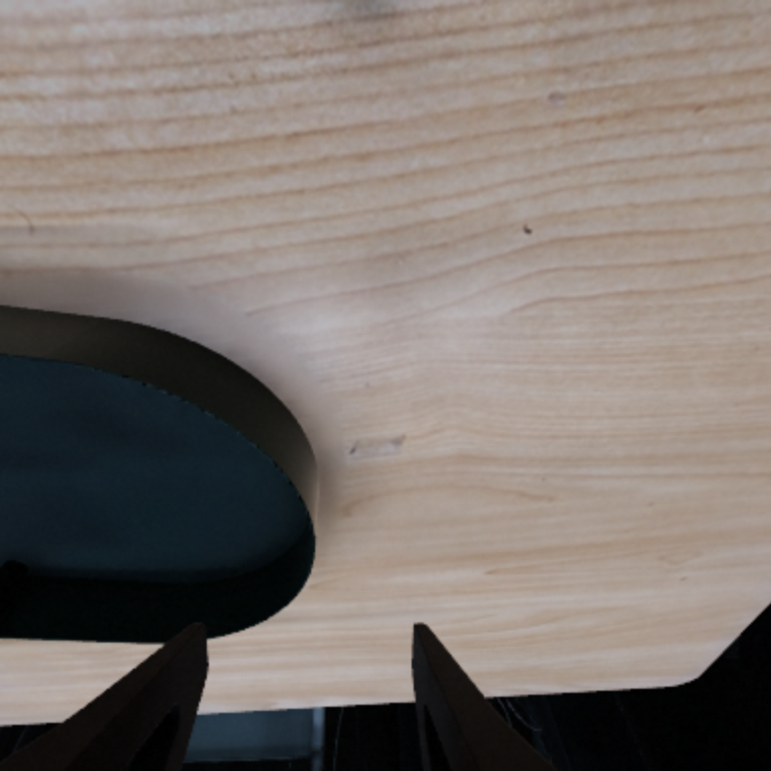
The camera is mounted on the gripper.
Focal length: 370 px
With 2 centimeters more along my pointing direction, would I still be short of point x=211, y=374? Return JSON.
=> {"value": true}
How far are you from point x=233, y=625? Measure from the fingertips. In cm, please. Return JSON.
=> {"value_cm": 10.7}
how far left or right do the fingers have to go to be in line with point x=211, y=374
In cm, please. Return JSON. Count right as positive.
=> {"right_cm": -3.4}
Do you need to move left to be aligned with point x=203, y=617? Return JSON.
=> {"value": true}
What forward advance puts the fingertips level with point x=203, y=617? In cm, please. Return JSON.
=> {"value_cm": 8.1}
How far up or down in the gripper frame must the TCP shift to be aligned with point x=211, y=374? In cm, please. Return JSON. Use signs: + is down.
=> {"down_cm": -6.1}
